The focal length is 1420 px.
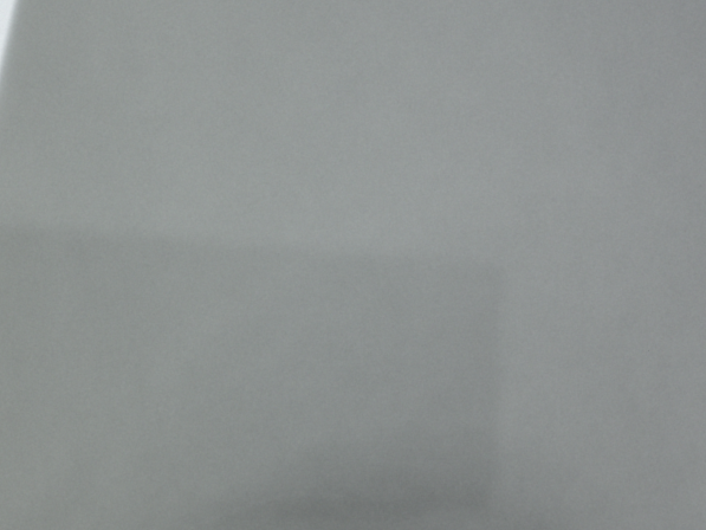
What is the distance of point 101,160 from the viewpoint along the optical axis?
15.1 cm

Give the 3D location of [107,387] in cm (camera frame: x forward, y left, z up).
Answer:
(15.4, 2.7, -1.3)

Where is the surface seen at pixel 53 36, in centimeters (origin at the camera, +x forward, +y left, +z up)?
(14.6, 3.1, 2.4)

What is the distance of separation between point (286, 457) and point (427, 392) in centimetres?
2.3

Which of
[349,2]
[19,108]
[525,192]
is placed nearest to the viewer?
[19,108]

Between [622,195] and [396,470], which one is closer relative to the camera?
[396,470]

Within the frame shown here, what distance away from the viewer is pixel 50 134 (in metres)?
0.146

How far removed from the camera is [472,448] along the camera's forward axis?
191 mm

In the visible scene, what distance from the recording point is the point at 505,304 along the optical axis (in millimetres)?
192

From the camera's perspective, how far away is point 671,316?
21.4 cm

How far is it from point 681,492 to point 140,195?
0.107m

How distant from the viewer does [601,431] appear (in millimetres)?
207

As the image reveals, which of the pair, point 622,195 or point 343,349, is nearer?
point 343,349

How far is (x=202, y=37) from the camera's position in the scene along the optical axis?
0.157m

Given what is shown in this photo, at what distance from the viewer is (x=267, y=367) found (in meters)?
0.168

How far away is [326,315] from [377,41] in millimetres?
33

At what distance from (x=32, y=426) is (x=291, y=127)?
46 mm

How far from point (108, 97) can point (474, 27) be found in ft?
0.177

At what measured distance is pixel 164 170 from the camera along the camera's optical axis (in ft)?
0.511

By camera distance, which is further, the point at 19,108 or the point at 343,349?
the point at 343,349

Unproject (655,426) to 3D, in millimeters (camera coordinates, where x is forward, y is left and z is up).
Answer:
(215, -44, -24)

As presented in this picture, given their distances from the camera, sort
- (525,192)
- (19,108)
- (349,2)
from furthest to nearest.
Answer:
(525,192), (349,2), (19,108)

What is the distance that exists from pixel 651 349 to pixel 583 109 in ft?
0.126
